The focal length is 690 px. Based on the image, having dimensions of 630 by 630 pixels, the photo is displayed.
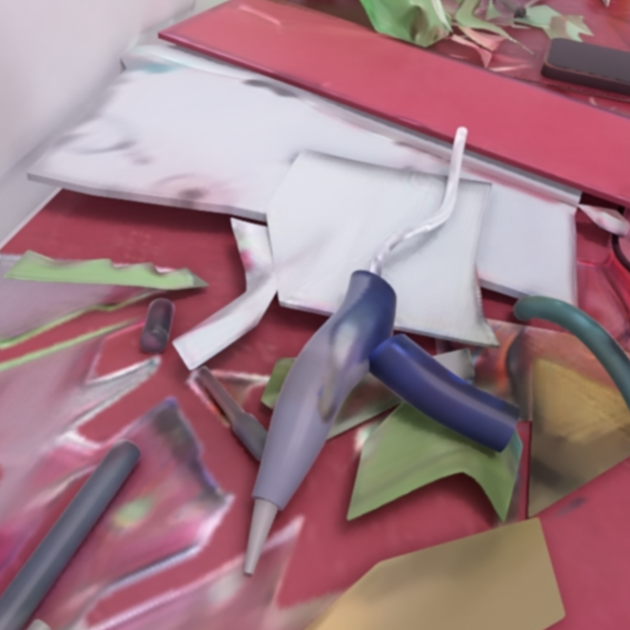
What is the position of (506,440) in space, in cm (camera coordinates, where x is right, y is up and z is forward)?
(8.7, -5.7, 31.1)

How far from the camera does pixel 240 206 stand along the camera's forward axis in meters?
0.44

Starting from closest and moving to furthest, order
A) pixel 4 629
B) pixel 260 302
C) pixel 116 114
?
pixel 4 629, pixel 260 302, pixel 116 114

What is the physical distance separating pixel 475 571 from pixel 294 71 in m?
0.41

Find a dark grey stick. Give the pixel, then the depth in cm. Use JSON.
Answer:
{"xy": [3, 628], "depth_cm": 25.3}

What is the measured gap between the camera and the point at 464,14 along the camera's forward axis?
68.3 centimetres

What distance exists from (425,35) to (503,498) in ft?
1.73

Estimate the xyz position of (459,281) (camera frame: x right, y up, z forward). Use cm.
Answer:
(8.6, 2.0, 41.1)

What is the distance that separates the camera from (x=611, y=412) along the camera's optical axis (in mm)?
365

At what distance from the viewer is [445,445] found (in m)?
0.32

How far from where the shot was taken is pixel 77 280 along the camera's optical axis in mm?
366

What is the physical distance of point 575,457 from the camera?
1.120 feet

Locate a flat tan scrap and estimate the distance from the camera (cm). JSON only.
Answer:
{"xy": [439, 625], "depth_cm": 27.4}

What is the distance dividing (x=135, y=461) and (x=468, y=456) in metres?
0.15

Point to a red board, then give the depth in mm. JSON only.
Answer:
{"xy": [263, 37], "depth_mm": 607}

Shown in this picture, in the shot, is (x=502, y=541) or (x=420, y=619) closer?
(x=420, y=619)

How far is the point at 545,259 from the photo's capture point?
17.36 inches

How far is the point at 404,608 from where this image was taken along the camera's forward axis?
10.91 inches

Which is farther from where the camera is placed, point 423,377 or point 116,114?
point 116,114

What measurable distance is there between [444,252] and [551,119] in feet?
0.71
